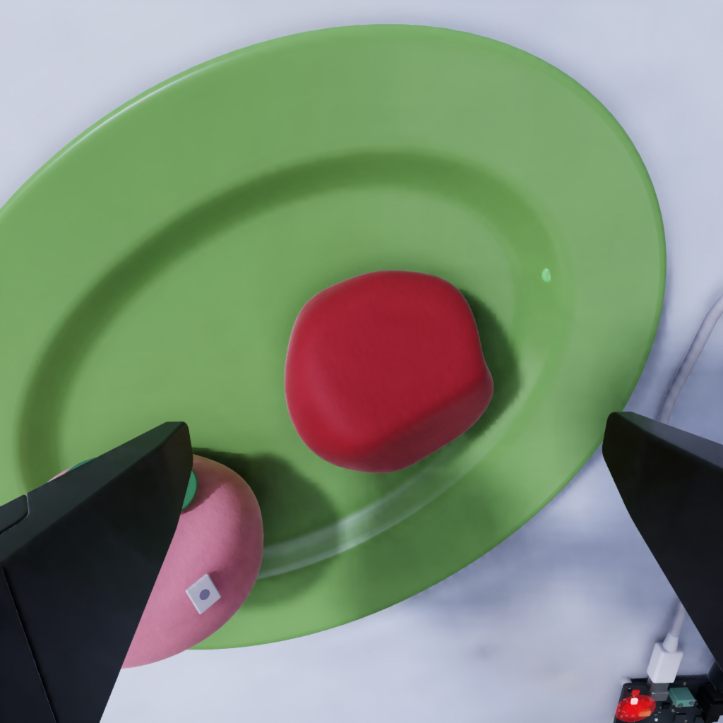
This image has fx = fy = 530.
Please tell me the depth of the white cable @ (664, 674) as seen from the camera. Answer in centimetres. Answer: 22.2
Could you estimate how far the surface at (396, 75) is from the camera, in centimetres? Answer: 12.0
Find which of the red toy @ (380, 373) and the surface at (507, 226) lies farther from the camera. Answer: surface at (507, 226)
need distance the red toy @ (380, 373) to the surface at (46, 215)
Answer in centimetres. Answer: 9.0
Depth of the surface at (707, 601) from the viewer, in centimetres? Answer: 8.3
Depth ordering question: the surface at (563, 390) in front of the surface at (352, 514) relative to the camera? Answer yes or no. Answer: Yes
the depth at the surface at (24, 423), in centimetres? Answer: 15.7
